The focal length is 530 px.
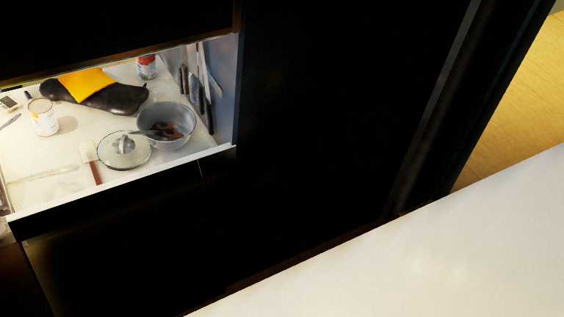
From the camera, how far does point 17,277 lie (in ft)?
5.45

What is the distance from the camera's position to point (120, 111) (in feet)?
6.09

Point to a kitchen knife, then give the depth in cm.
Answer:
(202,108), 181.9 cm

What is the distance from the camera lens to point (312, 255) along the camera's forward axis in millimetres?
2640

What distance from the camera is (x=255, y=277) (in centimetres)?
252.6

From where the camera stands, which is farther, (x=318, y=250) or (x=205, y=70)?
(x=318, y=250)

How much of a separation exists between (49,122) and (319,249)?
56.82 inches

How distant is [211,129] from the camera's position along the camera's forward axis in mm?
1797

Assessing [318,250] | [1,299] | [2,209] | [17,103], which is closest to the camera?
[2,209]

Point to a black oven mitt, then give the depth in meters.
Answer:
[114,99], 1.871 meters

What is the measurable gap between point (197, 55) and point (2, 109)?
2.340ft

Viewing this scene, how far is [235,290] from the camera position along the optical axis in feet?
8.09

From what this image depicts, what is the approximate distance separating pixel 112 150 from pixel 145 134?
11.8 cm

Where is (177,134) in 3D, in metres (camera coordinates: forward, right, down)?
(1.829, -0.359, -0.082)

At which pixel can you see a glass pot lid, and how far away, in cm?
[117,152], 172.8 cm

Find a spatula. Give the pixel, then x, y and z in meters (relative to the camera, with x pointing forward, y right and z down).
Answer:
(90, 150), at (1.751, -0.628, -0.025)

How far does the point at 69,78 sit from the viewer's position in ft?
6.22

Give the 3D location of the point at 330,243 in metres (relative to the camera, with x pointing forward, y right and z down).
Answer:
(2.701, 0.244, 0.430)

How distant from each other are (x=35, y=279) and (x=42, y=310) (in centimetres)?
17.5

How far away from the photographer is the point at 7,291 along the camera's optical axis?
1.68 meters

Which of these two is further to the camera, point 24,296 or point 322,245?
point 322,245

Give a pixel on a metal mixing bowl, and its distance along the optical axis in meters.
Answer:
(163, 111), 1.863 meters
